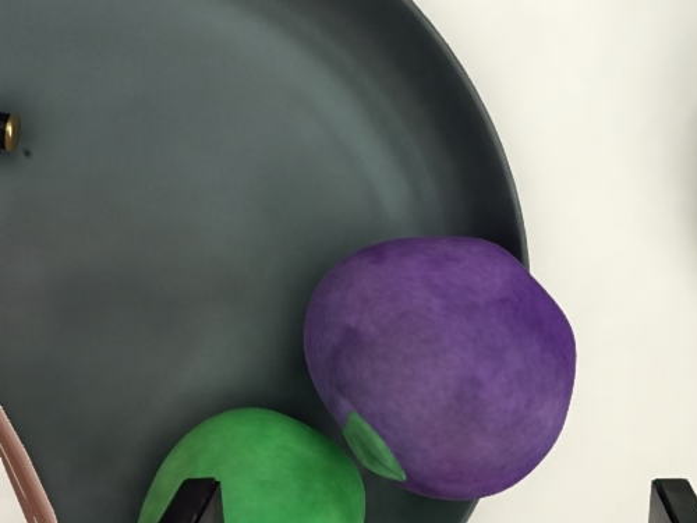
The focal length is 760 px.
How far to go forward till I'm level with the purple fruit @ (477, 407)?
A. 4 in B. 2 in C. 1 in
C

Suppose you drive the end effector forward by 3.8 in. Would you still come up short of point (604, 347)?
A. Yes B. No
A

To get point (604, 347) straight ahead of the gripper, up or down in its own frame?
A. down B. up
A

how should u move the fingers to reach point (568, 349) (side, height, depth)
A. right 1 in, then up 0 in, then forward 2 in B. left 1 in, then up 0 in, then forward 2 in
A

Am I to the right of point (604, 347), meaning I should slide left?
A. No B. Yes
A

